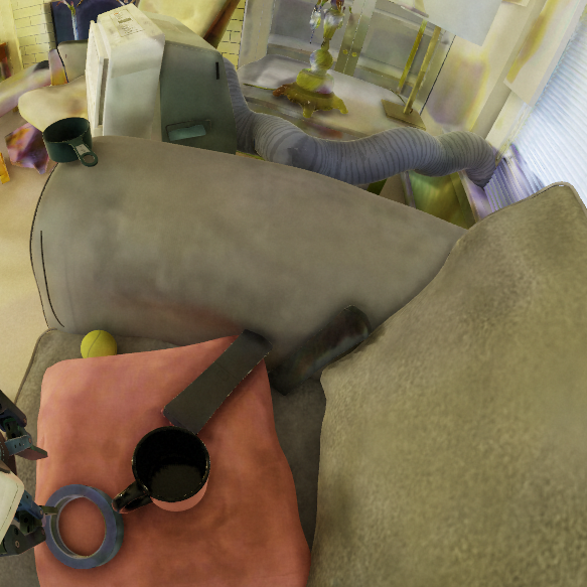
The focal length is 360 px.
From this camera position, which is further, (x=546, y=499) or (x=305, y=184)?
(x=305, y=184)

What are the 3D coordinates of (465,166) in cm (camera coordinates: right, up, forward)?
(54.9, 41.3, 102.3)

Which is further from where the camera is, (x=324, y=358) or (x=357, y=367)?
(x=324, y=358)

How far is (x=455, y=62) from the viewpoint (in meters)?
1.356

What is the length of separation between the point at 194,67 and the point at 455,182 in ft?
3.323

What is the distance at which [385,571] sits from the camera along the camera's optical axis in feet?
0.946

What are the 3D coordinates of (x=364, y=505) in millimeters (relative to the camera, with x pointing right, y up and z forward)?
(89, -236, 355)

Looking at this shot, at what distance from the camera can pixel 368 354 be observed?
0.476m

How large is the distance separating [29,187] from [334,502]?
1.750 m

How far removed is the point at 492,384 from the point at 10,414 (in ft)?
1.515

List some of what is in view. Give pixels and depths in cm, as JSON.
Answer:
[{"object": "dark rectangular bar", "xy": [182, 412], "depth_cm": 41.0}, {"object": "tape roll", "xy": [106, 551], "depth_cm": 29.1}]

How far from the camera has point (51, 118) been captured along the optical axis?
36.99 inches

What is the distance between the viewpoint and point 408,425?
0.371m

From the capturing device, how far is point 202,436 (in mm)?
435

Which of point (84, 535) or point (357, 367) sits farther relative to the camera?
point (357, 367)

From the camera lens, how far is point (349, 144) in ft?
2.963

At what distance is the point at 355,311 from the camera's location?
0.489m

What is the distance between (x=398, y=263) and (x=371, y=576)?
1.346 feet
